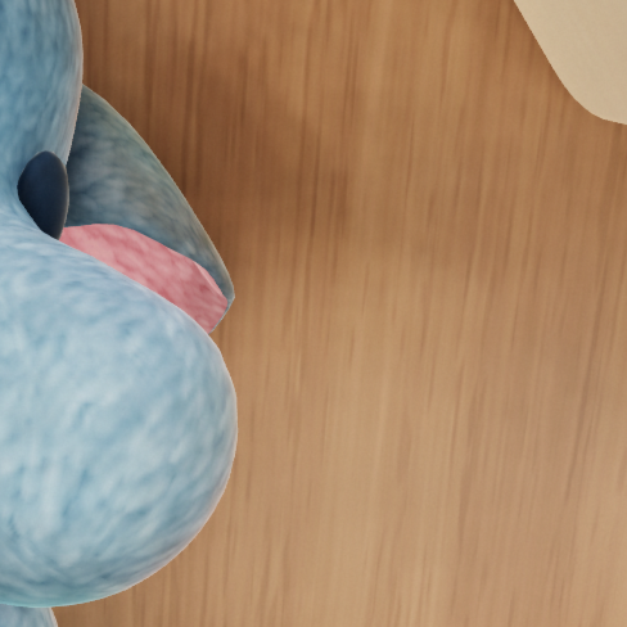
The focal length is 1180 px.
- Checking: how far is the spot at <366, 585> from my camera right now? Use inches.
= 5.6
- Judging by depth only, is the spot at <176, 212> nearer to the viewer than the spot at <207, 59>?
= yep
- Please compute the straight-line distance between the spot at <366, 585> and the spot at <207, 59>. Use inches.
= 2.5
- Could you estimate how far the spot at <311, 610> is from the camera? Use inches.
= 5.6
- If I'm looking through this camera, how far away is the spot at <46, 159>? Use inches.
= 2.5
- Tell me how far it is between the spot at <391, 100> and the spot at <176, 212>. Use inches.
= 2.0
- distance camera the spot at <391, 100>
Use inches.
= 5.0
